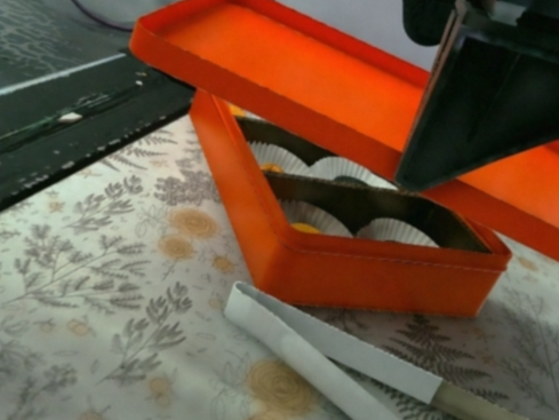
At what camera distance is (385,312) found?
0.499 m

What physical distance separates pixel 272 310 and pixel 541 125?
0.217 metres

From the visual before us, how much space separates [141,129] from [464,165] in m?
0.407

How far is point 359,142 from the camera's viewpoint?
29.9 cm

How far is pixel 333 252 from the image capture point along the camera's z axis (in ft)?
1.473

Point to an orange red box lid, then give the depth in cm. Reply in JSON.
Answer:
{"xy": [236, 53], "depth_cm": 37.8}

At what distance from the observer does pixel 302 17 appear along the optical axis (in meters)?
0.479

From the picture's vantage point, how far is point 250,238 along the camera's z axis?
1.605 ft

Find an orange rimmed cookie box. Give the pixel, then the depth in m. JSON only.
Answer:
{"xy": [440, 292], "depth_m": 0.507}

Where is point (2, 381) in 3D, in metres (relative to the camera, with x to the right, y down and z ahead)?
(-0.147, 0.092, 0.324)

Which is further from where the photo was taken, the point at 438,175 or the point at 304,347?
the point at 304,347

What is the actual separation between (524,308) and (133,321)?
1.172ft

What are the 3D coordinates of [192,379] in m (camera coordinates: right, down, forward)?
(-0.052, 0.101, 0.373)

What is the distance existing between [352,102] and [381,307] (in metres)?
0.179

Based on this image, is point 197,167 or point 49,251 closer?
point 49,251

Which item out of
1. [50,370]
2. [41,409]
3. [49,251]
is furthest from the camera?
[49,251]

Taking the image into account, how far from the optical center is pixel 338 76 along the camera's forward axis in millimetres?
429

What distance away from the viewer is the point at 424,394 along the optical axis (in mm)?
414

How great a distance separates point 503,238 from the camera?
2.258 ft
